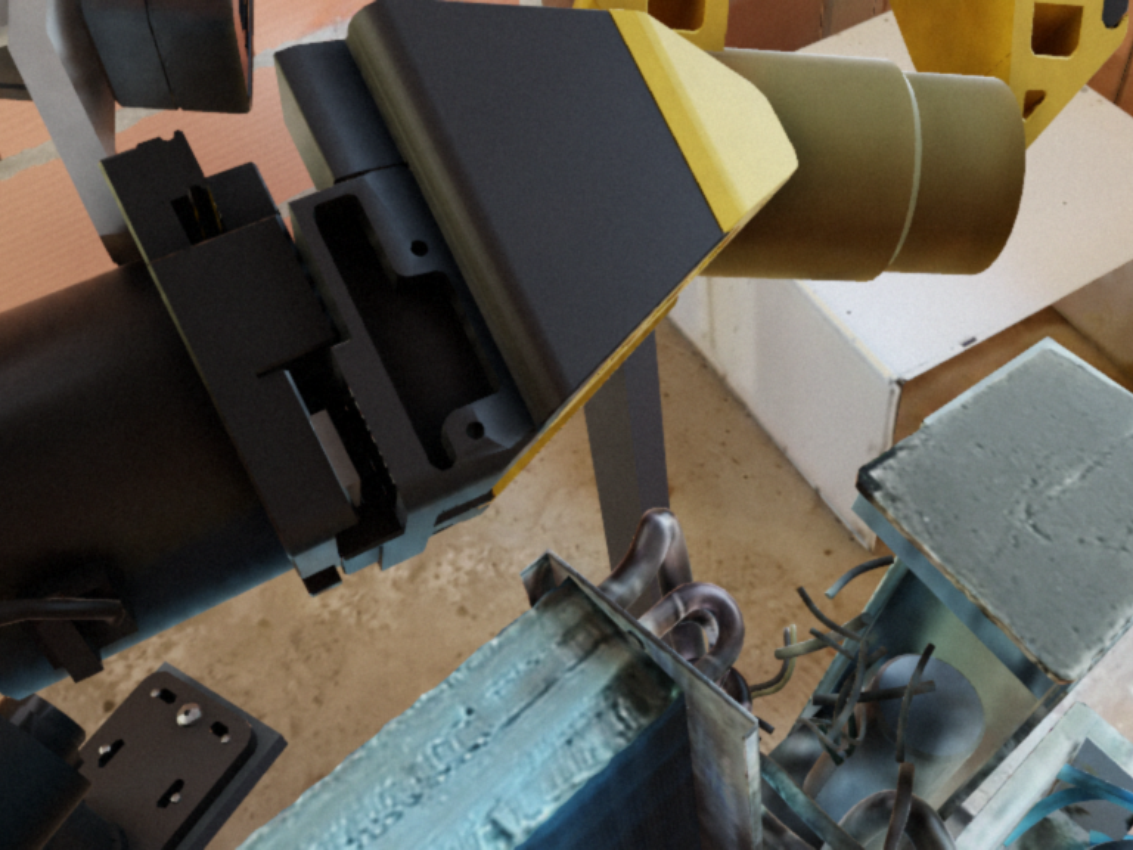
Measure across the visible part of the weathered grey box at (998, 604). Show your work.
Actual size ≈ 7.5 cm
Edges: (857, 472), (1080, 681)
Size in the image = √((1080 - 857)² + (681 - 472)²) = 306 px
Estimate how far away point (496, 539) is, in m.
1.47
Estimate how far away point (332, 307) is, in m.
0.16
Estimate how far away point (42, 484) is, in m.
0.16
